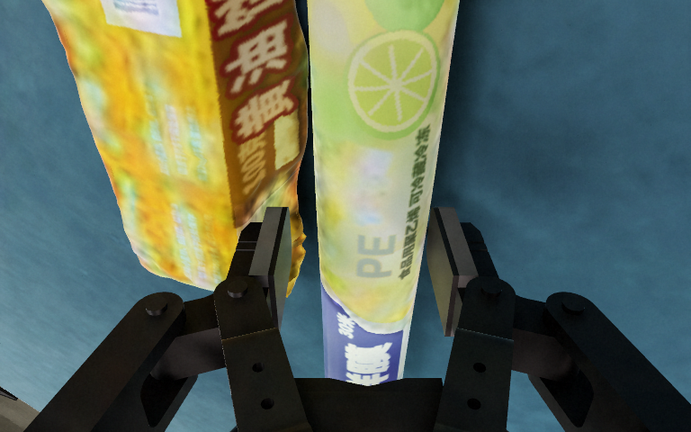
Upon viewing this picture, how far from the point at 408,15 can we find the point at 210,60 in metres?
0.05

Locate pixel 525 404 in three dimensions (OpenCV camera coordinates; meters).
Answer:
(0.087, 0.091, 0.257)

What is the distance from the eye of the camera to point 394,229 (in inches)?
6.31

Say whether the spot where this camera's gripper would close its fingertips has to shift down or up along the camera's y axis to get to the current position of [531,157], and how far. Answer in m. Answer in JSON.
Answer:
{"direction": "up", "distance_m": 0.026}

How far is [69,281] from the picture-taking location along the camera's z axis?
33.3cm

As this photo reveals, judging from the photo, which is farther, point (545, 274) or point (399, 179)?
point (545, 274)

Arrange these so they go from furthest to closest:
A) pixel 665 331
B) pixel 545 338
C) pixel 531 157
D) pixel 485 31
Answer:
pixel 665 331 > pixel 531 157 > pixel 485 31 > pixel 545 338

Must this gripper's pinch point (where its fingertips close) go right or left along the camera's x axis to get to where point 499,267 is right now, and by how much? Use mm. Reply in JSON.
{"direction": "right", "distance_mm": 54}

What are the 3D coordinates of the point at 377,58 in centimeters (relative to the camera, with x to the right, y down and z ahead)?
(0.7, -3.6, 12.1)

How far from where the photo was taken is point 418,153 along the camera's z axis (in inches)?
5.66

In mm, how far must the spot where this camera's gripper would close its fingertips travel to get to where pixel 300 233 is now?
46

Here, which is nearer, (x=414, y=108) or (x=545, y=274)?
(x=414, y=108)

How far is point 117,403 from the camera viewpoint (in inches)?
4.15

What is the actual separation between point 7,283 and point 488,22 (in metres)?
0.37

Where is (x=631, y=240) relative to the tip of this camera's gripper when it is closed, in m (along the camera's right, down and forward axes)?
(0.090, 0.001, 0.004)

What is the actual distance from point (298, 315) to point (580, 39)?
185 millimetres

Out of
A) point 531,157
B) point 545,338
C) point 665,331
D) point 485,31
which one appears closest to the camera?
point 545,338

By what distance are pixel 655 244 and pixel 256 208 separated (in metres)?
0.13

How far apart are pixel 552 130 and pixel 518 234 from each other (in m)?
0.04

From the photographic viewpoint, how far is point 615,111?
149 mm

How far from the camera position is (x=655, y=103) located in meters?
0.14

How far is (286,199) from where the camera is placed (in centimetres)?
19.9

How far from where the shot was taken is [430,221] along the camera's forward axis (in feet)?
0.56

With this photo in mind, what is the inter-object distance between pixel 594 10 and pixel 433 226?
2.87 inches

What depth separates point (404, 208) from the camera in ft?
0.51

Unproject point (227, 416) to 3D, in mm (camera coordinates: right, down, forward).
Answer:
(-88, 148, 394)
